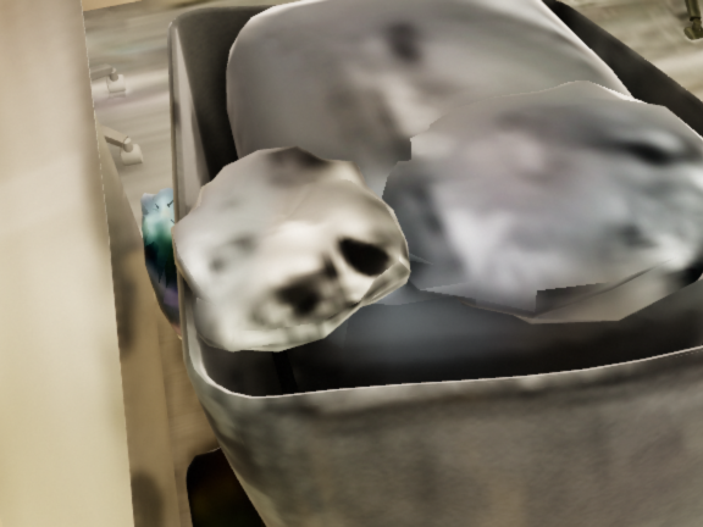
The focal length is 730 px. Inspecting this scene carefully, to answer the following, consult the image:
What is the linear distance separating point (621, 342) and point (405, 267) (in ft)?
0.422

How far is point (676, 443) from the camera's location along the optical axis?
12.63 inches

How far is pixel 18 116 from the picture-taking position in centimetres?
35.1

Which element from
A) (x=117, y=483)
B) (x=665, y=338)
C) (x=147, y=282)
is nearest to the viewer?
(x=117, y=483)

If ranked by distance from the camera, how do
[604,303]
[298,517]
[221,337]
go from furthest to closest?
[298,517] > [604,303] > [221,337]

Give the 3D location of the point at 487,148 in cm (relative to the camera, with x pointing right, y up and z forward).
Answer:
(6.7, 5.7, 35.8)

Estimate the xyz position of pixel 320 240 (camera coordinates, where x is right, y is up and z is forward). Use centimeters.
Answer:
(-1.3, 0.9, 30.4)

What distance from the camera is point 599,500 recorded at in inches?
13.39

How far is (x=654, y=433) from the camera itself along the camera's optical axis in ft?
1.021

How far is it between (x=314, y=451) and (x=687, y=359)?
0.500 feet

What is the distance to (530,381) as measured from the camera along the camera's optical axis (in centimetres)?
28.1

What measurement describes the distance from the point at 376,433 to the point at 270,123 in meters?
0.190

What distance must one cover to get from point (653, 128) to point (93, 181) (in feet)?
0.876

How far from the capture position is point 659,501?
35.8 cm

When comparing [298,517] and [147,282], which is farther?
[147,282]

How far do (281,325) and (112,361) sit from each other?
2.52 inches

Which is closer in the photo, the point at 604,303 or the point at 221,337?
the point at 221,337

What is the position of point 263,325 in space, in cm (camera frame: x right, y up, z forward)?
(-3.5, -2.4, 28.6)

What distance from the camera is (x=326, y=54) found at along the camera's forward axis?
1.395 feet

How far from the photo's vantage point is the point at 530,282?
0.310 m

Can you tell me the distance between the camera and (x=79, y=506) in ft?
0.746

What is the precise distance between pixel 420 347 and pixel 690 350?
111 mm

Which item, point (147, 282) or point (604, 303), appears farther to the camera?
point (147, 282)
